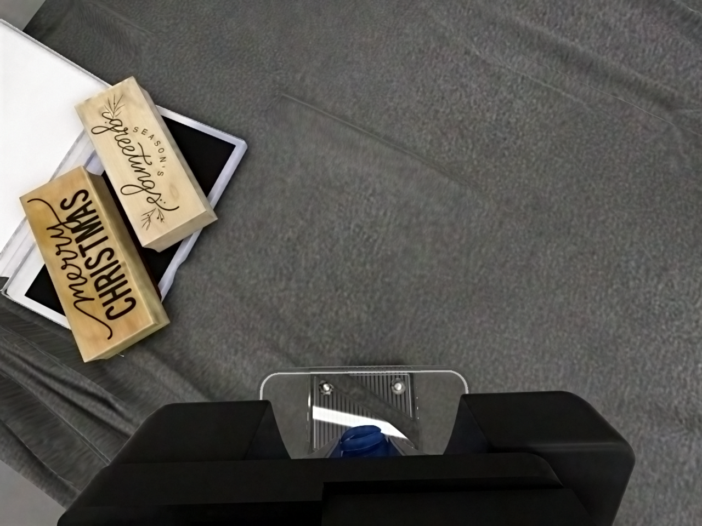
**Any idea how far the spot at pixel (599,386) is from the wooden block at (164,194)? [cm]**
34.4 cm

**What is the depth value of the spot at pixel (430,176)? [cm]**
23.2 cm

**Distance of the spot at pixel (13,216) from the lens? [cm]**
23.8 cm

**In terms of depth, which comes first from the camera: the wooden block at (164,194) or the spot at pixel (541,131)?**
the wooden block at (164,194)

